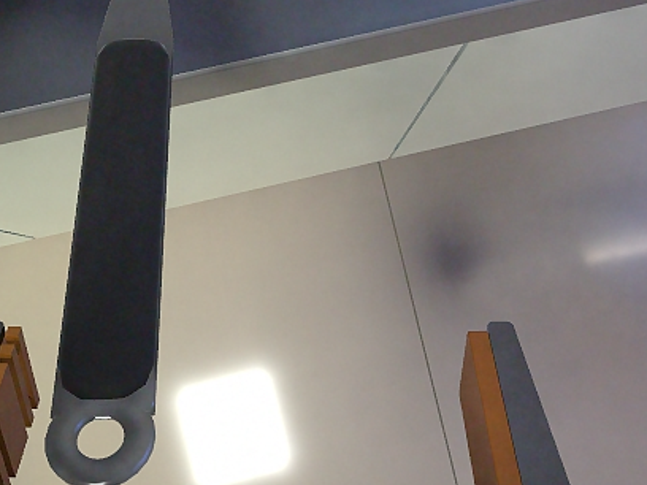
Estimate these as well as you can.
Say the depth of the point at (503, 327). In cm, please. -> about 14.3 centimeters
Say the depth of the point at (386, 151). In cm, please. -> about 94.8 centimeters
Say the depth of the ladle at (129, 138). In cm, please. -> about 22.6 centimeters
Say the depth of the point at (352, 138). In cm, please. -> about 81.4 centimeters
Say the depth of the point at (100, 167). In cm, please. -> about 22.0 centimeters
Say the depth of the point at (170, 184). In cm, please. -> about 83.5 centimeters
